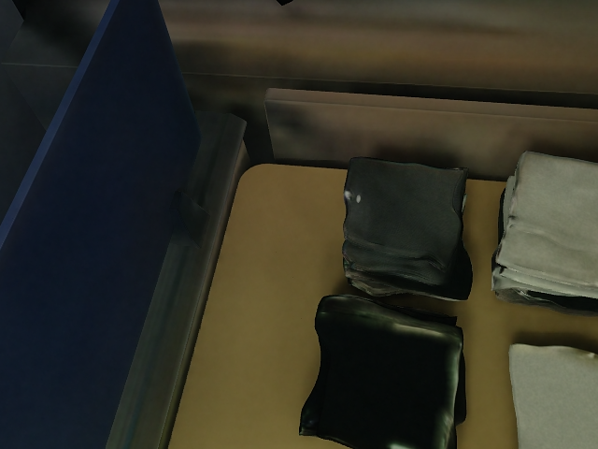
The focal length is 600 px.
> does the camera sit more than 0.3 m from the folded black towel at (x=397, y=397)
Yes
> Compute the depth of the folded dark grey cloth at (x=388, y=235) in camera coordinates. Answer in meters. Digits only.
0.747
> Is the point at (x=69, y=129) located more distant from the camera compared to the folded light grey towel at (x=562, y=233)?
No
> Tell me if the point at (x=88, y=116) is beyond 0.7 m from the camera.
No
